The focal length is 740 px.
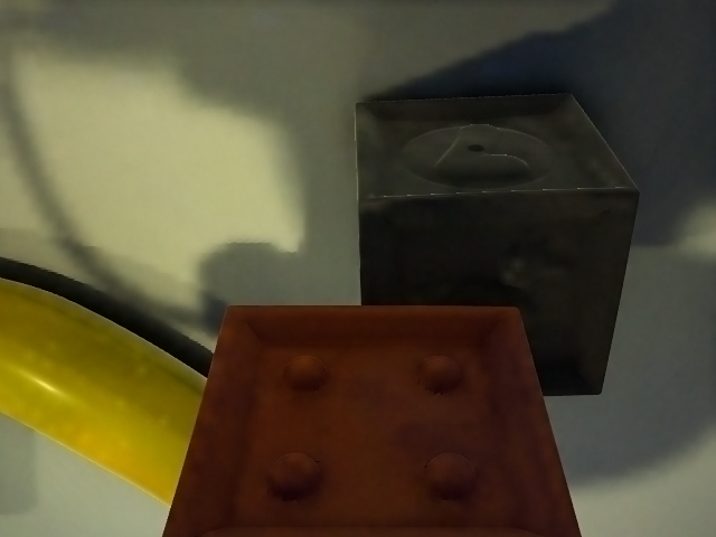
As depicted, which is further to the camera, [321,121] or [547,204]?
[321,121]

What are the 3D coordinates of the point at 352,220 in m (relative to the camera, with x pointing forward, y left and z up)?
(0.208, 0.001, 0.013)

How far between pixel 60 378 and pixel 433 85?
4.85 inches

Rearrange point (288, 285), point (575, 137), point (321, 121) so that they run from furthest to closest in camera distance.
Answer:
point (288, 285), point (321, 121), point (575, 137)

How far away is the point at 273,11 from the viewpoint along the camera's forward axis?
176 mm

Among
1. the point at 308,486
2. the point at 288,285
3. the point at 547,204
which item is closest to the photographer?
the point at 308,486

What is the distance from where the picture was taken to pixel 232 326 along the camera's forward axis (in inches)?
5.19

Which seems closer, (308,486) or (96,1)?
(308,486)

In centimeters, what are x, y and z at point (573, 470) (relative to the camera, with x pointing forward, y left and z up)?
(26.5, -7.7, -7.2)

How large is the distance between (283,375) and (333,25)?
93mm

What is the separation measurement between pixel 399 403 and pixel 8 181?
5.41 inches

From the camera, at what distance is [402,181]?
156mm

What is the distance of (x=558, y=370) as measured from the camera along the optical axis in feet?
0.561

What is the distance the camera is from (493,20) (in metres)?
0.178

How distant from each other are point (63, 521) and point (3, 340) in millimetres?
117

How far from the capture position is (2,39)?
0.590 ft

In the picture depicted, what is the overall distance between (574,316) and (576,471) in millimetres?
123

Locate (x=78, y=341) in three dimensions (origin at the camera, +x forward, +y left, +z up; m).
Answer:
(0.201, 0.076, -0.020)

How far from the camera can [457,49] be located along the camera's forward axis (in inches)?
7.15

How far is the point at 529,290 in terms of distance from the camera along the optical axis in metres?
0.160

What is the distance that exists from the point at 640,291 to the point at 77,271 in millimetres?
166

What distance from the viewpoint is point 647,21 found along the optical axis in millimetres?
178

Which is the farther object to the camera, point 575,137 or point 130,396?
point 130,396
